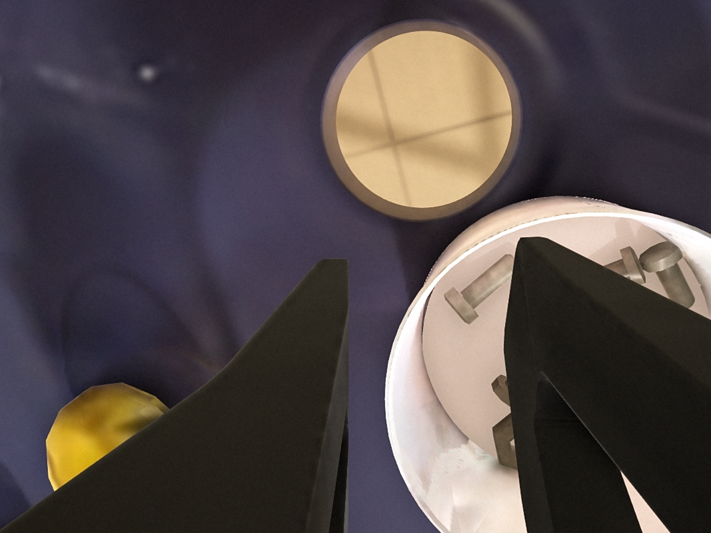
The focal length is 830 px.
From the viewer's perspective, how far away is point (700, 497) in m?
0.04

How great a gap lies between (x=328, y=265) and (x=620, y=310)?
0.03m

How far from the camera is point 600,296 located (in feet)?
0.19

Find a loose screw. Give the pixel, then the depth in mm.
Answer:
(503, 266), 162 mm

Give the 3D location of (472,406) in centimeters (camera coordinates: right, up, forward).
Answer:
(2.4, -2.9, 17.2)

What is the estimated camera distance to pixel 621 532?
0.07 meters

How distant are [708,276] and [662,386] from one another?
0.12 meters

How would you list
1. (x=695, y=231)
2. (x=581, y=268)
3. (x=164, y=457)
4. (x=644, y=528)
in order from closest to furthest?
1. (x=164, y=457)
2. (x=581, y=268)
3. (x=695, y=231)
4. (x=644, y=528)

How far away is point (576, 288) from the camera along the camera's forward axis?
0.06 metres

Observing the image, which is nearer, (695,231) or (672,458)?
(672,458)

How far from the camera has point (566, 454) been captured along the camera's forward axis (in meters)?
0.07

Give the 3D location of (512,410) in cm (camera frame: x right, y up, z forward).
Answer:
(1.6, -1.5, 8.4)

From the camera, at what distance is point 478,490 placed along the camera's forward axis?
0.514 ft

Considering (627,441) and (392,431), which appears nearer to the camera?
(627,441)

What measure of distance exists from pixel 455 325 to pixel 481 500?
0.04m

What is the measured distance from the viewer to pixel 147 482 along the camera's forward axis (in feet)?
0.12

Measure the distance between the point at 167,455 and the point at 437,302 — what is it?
0.13 m

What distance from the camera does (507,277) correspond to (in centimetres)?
16.3
